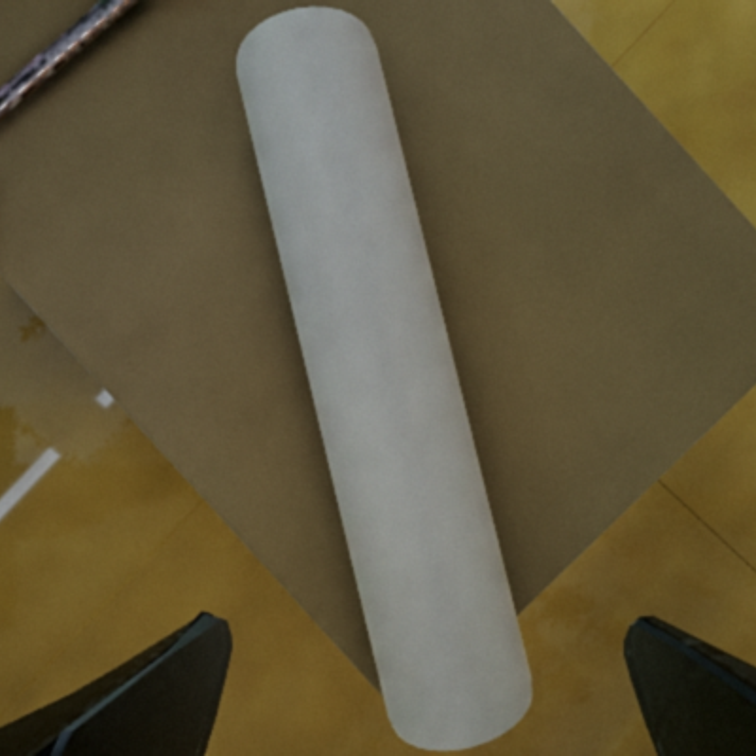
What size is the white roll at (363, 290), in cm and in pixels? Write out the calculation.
Real size ≈ 28.3 cm
Edges: (297, 7), (471, 746)
Size in the image = √((471 − 297)² + (746 − 7)²) = 759 px
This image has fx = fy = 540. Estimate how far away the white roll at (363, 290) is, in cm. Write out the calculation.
Depth = focal length × real size / size in the image = 540 × 28.3 / 759 = 20.1 cm
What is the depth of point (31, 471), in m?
0.387
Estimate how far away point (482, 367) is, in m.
0.263
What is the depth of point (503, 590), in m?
0.212
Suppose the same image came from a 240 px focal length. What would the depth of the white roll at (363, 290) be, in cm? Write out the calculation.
Depth = focal length × real size / size in the image = 240 × 28.3 / 759 = 8.9 cm
